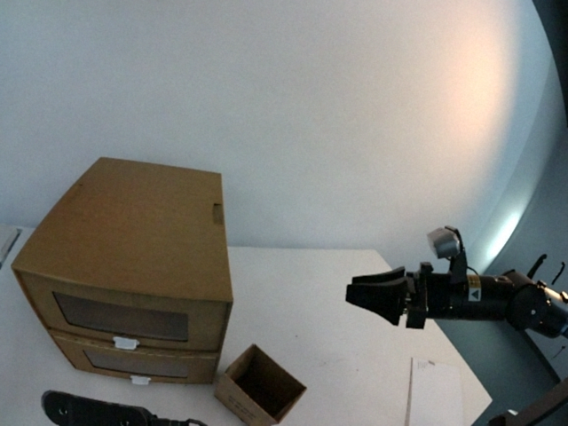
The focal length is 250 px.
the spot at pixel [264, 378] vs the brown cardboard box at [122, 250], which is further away the spot at pixel [264, 378]
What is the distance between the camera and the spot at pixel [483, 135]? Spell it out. eight hundred ninety-nine millimetres
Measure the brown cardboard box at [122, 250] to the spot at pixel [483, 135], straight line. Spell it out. one thousand four hundred millimetres
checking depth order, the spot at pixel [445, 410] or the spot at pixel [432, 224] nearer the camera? the spot at pixel [445, 410]
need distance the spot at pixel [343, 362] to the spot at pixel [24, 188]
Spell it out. nine hundred ninety-one millimetres
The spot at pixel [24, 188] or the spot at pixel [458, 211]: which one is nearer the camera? the spot at pixel [24, 188]
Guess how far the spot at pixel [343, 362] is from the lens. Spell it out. five hundred thirteen millimetres
